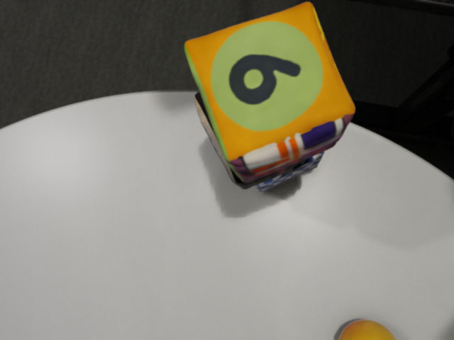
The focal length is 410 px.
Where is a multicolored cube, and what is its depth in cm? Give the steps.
Position in the image: (279, 71)
Edge pixels: (245, 21), (301, 160)
Apparent size = sqrt((301 - 245)^2 + (160 - 21)^2) = 150 px
Actual size: about 8.8 cm
Distance from the camera = focal length * actual size / apparent size = 410 * 8.8 / 150 = 24.1 cm
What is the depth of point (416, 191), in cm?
45.6
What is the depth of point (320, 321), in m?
0.437
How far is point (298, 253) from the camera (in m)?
0.448
